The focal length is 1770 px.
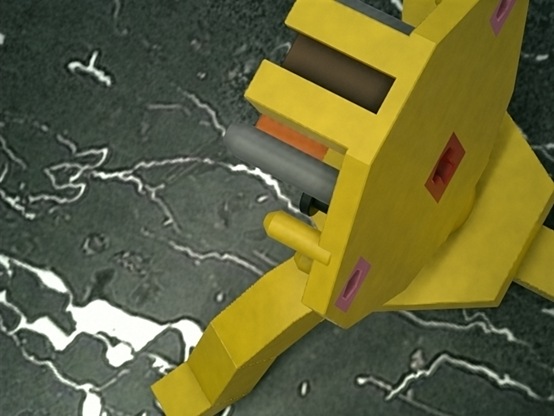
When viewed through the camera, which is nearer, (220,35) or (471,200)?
(471,200)

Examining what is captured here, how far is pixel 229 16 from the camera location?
0.564m

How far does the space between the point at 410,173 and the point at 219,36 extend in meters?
0.192

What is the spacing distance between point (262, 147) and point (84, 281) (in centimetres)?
17.9

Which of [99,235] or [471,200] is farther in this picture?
[99,235]

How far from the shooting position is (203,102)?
560 mm

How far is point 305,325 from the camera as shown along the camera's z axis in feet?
1.632

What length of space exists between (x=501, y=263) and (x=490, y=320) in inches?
2.46

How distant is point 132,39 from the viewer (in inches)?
22.45

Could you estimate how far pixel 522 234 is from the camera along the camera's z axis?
1.529ft

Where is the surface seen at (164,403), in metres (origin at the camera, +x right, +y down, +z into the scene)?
(-0.034, 0.059, 0.531)

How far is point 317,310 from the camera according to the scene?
37.5 cm

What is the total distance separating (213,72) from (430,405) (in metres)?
0.127

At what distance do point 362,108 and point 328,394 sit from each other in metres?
0.192

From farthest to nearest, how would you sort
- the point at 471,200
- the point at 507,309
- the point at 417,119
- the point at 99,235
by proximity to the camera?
the point at 99,235, the point at 507,309, the point at 471,200, the point at 417,119

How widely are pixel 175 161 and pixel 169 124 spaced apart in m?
0.012

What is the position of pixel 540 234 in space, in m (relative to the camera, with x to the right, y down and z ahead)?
(0.071, 0.007, 0.476)

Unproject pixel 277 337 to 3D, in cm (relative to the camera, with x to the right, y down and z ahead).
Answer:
(0.0, 3.6, 49.2)

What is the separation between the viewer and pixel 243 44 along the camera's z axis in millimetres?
561

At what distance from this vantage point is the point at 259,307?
494mm

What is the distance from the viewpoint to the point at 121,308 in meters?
0.552

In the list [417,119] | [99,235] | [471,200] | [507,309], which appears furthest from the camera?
[99,235]

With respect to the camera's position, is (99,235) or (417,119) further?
(99,235)
